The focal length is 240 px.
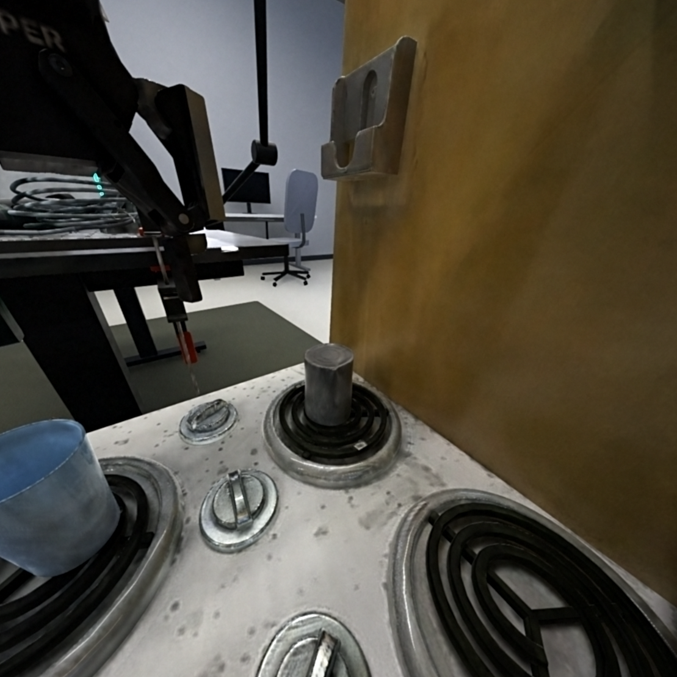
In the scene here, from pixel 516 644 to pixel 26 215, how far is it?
1.776ft

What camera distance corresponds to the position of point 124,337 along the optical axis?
148.6 cm

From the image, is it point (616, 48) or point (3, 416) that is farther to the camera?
point (3, 416)

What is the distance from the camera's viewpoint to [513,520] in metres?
0.157

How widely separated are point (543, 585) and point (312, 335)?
63.16 inches

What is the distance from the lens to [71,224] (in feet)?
0.882

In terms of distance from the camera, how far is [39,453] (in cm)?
11.2

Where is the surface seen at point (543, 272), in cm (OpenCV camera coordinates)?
(11.8, -3.7, 15.6)

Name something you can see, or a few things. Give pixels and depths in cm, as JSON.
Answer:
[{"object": "blue cup", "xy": [12, 499], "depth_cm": 7.8}, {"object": "stove knob", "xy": [199, 420], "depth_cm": 20.8}, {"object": "dark grey cylinder", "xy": [328, 370], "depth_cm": 18.5}, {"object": "coiled grey cable", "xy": [94, 215], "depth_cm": 28.1}]

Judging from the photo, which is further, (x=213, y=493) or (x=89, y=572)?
(x=213, y=493)

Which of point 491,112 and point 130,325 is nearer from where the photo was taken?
point 491,112

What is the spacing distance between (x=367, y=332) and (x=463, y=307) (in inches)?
4.35

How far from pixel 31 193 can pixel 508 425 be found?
524 mm

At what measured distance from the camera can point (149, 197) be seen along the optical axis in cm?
11.4

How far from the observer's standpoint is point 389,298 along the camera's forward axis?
25.0 cm

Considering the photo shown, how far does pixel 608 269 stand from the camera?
0.137 m

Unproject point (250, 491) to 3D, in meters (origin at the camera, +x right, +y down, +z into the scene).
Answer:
(-0.064, 0.108, 0.158)

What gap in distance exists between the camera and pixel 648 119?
121 millimetres
